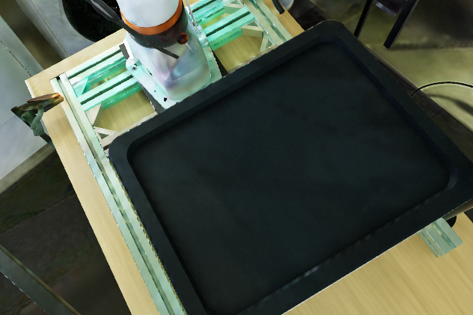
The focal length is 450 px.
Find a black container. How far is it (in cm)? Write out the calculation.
Location: (254, 202)
Endpoints: (155, 251), (418, 103)
Size in the image = sqrt((418 - 155)^2 + (251 - 103)^2) = 302 px
True size ≈ 46.8 cm
Depth = focal length * true size / size in the image = 450 * 46.8 / 302 = 69.7 cm
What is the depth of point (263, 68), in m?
0.774
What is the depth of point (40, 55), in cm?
204.8
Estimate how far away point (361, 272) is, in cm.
79.5
